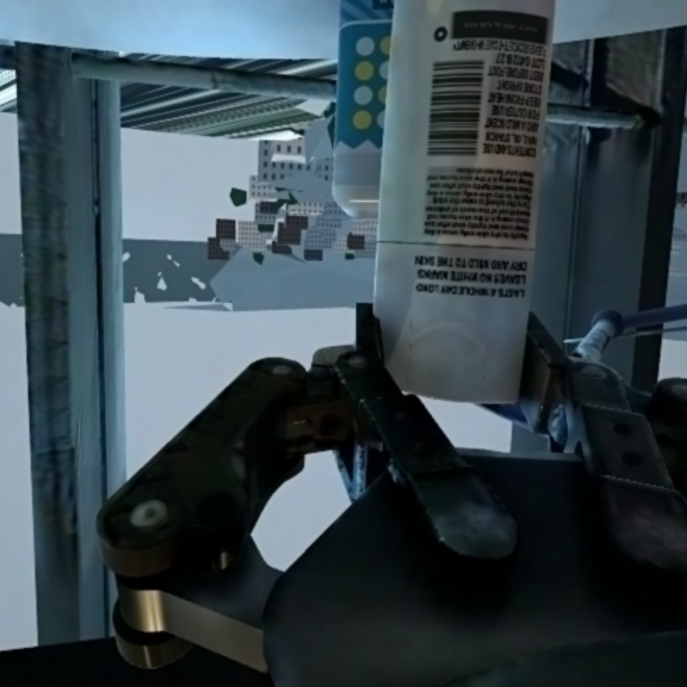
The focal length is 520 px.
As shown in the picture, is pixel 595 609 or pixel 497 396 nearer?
pixel 595 609

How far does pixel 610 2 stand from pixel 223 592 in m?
0.270

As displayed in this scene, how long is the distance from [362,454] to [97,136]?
3.066ft

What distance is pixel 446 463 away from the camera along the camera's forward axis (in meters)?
0.088

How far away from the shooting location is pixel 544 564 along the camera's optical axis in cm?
7.9

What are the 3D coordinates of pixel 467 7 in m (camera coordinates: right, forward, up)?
(0.033, 0.132, 0.088)

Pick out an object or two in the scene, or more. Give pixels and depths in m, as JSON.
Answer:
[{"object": "white bottle", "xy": [466, 118], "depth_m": 0.137}]

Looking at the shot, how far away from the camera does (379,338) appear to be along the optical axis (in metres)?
0.143

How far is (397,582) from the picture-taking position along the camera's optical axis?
2.94 inches

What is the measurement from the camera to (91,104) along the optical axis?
0.834m

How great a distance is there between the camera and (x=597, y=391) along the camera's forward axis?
11.9 centimetres

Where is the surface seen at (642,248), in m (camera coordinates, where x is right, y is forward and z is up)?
(0.538, 0.941, 0.172)

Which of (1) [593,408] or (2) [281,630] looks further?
(1) [593,408]

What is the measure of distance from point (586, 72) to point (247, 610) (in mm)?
1252

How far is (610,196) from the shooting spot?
39.76 inches

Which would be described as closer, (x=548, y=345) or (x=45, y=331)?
(x=548, y=345)

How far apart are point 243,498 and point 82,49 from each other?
91.8 centimetres

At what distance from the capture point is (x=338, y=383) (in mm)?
123
